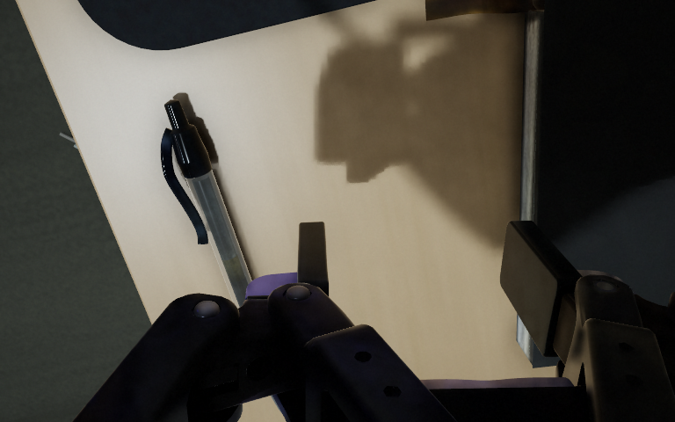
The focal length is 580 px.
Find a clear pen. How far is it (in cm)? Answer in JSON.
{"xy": [232, 269], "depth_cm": 21.8}
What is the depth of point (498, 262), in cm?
23.5
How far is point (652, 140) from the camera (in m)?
0.20
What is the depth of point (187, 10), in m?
0.19
